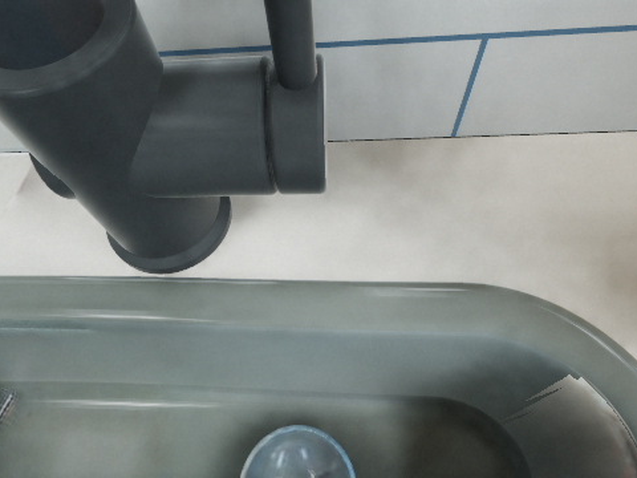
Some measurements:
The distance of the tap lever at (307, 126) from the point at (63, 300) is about 8 cm.
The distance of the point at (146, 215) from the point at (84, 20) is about 4 cm.
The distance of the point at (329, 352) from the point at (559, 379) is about 5 cm.
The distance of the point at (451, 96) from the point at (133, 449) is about 16 cm.
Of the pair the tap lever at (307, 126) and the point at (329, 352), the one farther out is the point at (329, 352).
